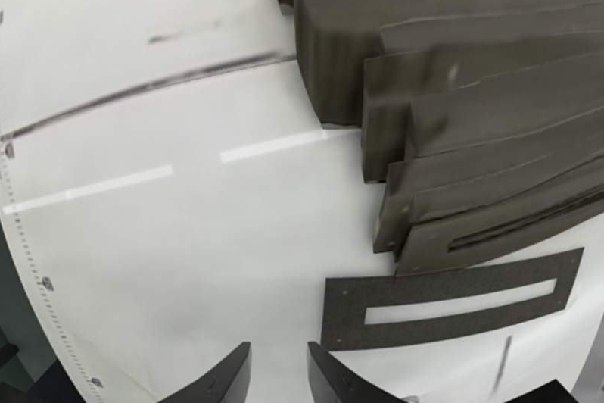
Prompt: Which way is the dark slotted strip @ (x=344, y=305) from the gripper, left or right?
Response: Right

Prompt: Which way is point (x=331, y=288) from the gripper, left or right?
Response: Right

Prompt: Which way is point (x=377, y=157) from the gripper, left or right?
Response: Right

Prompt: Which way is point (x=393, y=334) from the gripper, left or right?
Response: Right

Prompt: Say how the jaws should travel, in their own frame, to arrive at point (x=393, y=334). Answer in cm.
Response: Right by 7.1 cm, down by 2.4 cm, forward by 3.1 cm

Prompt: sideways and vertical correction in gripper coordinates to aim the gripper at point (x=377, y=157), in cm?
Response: Right by 4.4 cm, up by 8.8 cm

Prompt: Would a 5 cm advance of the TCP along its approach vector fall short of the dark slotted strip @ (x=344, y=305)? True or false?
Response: False

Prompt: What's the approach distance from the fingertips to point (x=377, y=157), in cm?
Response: 2.0 cm

